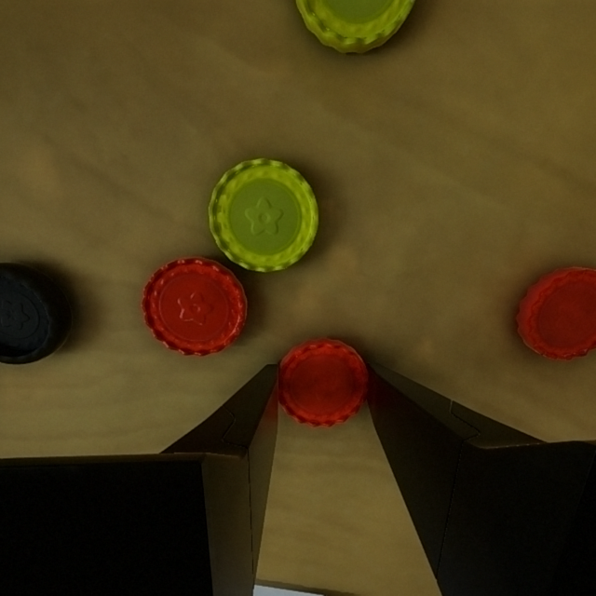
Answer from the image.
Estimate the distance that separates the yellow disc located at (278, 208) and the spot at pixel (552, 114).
~8.6 centimetres
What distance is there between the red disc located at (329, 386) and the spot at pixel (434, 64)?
Straight line: 10.2 centimetres.
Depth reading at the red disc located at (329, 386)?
10.5 centimetres from the camera.
